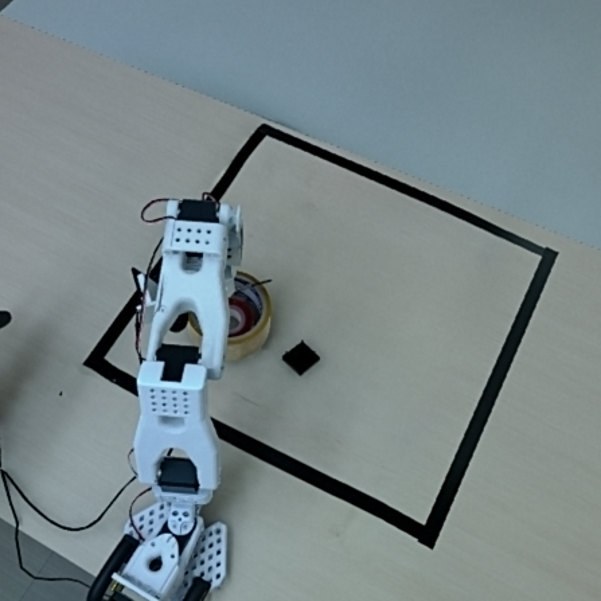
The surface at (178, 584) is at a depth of 0.63 m.
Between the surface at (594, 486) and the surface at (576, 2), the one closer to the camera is the surface at (594, 486).
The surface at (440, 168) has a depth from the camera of 0.94 m.
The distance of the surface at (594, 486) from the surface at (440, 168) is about 0.45 m.
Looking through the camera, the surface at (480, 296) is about 0.85 m away.
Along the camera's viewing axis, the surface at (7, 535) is 1.36 m out.
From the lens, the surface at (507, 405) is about 0.78 m away.
